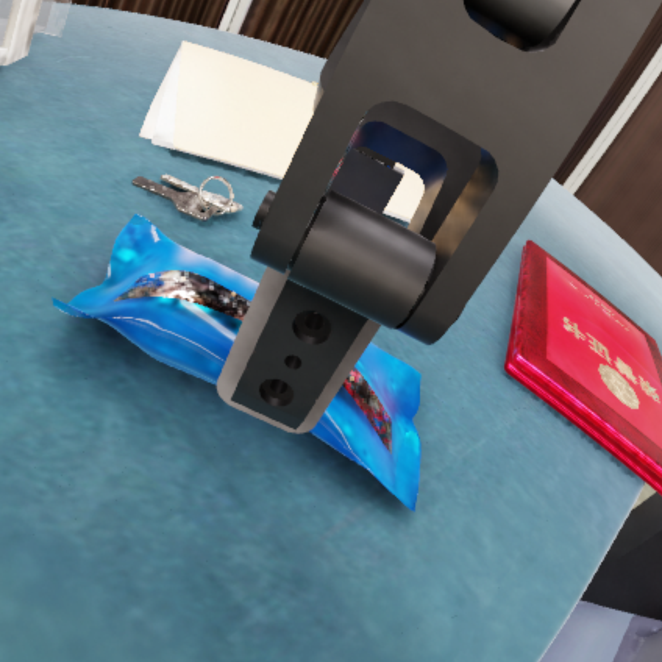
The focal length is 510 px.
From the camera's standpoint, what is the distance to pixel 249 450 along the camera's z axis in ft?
0.469

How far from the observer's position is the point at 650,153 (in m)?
1.141

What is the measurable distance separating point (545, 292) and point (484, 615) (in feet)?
0.815

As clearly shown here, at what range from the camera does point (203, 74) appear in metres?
0.387

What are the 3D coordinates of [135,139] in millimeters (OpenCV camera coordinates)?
(-107, -107, 257)

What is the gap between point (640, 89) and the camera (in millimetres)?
1095

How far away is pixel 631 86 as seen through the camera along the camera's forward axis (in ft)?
3.627

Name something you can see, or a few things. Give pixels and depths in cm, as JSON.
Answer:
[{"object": "small silver keys", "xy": [197, 200], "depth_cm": 22.5}, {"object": "red certificate folder", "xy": [600, 397], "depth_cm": 25.2}, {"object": "blue packet", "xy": [161, 280], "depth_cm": 14.1}]

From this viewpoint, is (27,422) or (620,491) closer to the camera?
(27,422)

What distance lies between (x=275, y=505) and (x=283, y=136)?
27.7cm

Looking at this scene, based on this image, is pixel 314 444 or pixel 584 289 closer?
pixel 314 444

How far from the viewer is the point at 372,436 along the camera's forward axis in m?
0.151

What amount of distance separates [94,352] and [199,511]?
5.9cm

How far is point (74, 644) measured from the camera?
0.083 meters

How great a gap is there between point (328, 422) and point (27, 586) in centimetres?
8.8

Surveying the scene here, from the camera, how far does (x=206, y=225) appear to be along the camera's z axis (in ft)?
0.727

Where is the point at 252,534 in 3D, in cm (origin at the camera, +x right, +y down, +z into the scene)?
(-2.0, 5.2, 12.3)

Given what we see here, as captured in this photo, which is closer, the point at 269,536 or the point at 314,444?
the point at 269,536
